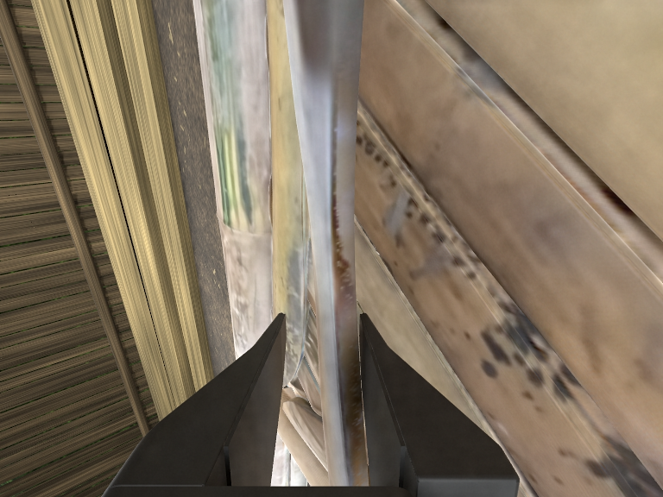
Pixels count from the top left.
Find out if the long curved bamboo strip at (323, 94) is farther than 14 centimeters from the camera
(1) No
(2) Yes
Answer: (1) No
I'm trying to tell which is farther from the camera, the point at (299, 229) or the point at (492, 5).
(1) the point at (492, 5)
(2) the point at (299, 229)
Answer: (2) the point at (299, 229)
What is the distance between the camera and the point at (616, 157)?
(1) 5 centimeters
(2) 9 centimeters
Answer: (2) 9 centimeters
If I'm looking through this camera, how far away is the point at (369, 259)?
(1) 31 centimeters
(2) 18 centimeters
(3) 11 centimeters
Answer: (2) 18 centimeters
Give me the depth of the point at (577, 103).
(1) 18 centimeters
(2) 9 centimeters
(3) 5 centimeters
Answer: (2) 9 centimeters
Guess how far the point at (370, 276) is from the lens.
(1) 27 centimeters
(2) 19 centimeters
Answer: (2) 19 centimeters
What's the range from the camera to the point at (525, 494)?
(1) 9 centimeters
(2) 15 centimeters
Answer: (2) 15 centimeters
